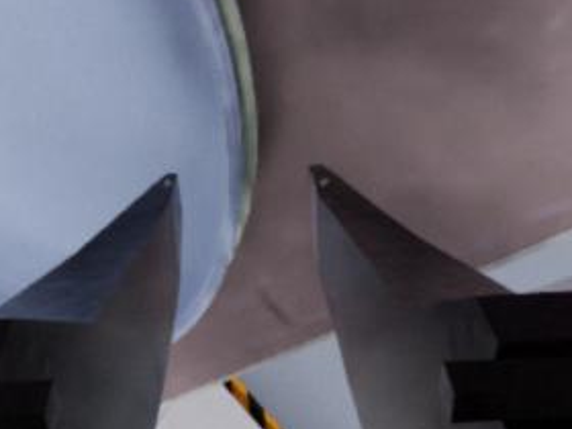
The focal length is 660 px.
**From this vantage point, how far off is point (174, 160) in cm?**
From the viewpoint of this photo, point (174, 160) is 18 cm away.

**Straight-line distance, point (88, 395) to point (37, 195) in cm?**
From point (88, 395) to point (37, 195) it is 15 cm.

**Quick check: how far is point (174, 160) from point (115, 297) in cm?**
Between point (174, 160) and point (115, 297), the distance is 9 cm.

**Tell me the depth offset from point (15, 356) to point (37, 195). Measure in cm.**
The extra depth of point (37, 195) over point (15, 356) is 15 cm.

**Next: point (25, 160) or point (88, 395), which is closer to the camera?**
Looking at point (25, 160) and point (88, 395), what sits nearer the lens is point (88, 395).

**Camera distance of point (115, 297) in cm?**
Looking through the camera, point (115, 297) is about 9 cm away.

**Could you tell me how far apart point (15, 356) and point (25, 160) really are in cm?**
The actual distance between point (15, 356) and point (25, 160) is close to 16 cm.

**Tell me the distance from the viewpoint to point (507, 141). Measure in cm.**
From the lens, point (507, 141) is about 16 cm away.

